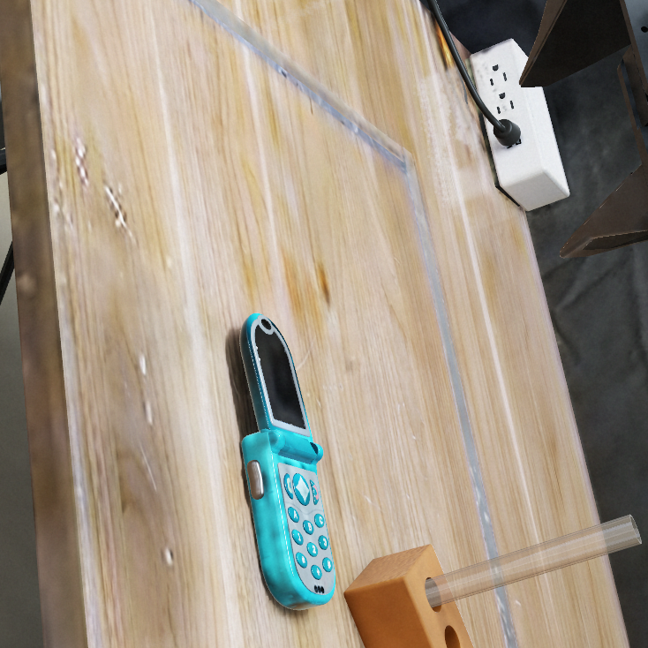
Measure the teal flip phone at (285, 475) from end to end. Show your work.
True size ~ 15.9 cm
Edges: (261, 314), (306, 609)
Size in pixels = sqrt((306 - 261)**2 + (609 - 314)**2) = 298 px
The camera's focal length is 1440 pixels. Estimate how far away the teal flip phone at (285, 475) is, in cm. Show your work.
Distance = focal length * true size / size in pixels = 1440 * 15.9 / 298 = 76.8 cm
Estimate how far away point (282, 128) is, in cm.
92.4
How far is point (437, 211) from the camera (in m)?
1.133
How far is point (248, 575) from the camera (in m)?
0.707
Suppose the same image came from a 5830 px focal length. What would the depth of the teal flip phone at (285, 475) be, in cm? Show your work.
Distance = focal length * true size / size in pixels = 5830 * 15.9 / 298 = 311.1 cm
